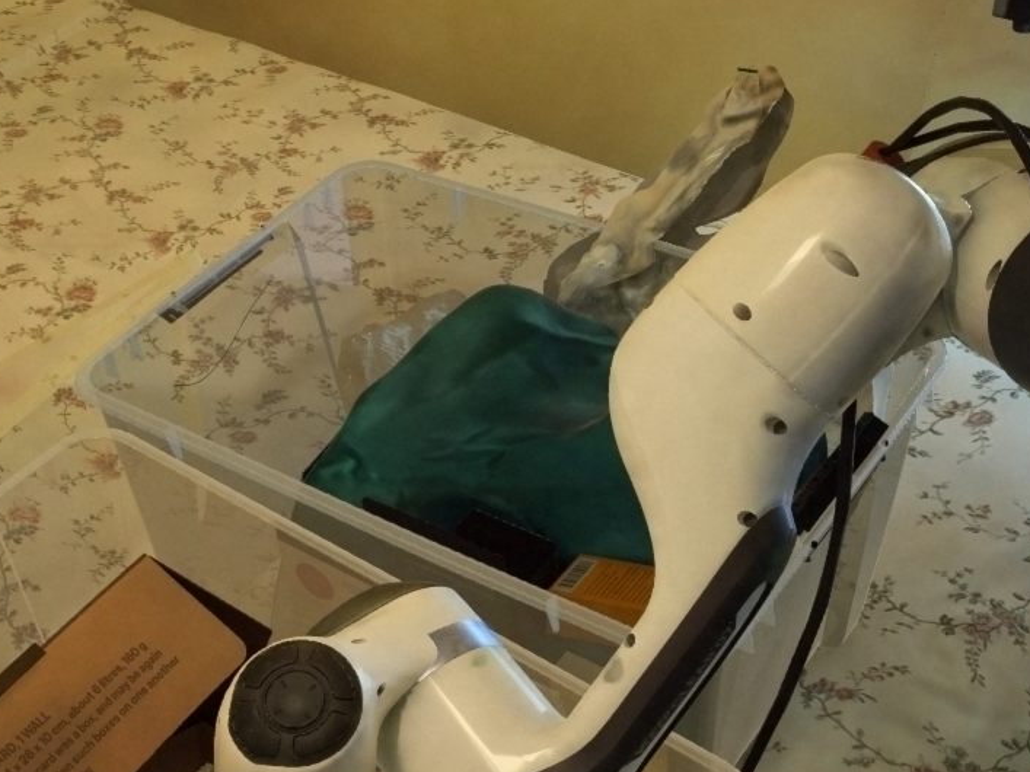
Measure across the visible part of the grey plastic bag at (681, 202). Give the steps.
Real size ≈ 22.8 cm
Edge pixels: (581, 316), (785, 87)
Size in pixels = √((785 - 581)² + (316 - 87)²) = 307 px
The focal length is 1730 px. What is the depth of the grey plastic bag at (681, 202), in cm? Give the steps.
Distance = focal length · real size / size in pixels = 1730 · 22.8 / 307 = 128.5 cm
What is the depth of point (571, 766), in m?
0.88
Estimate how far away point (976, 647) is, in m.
1.35
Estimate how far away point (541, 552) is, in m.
1.16
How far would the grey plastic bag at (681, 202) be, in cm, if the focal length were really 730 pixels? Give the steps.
Distance = focal length · real size / size in pixels = 730 · 22.8 / 307 = 54.2 cm
